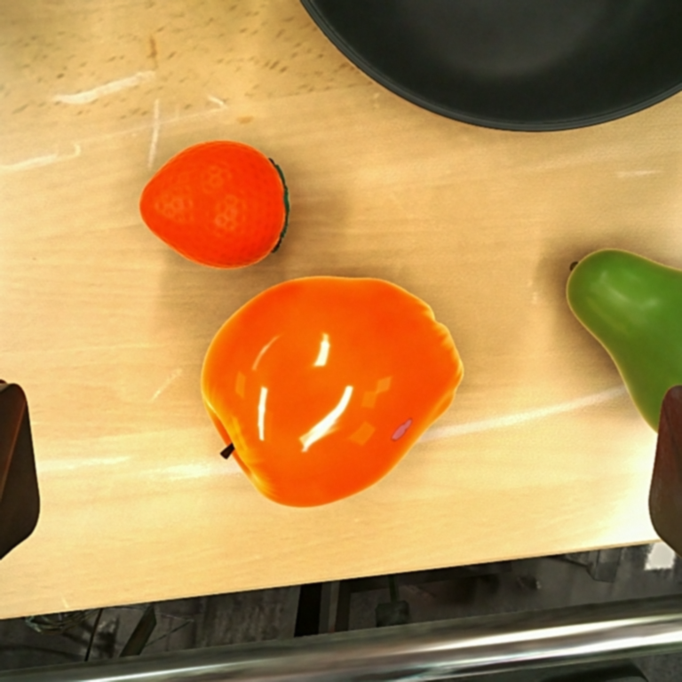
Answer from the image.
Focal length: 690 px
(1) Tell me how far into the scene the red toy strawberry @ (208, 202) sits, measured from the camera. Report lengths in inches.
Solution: It's about 9 inches away.
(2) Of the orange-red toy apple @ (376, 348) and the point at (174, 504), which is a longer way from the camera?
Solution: The point at (174, 504) lies farther out.
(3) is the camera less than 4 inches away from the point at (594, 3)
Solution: No.
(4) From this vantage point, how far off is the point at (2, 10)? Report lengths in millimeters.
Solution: Depth: 271 millimeters.
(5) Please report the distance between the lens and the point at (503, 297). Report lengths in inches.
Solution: Its depth is about 11 inches.
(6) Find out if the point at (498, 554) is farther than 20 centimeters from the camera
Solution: Yes.
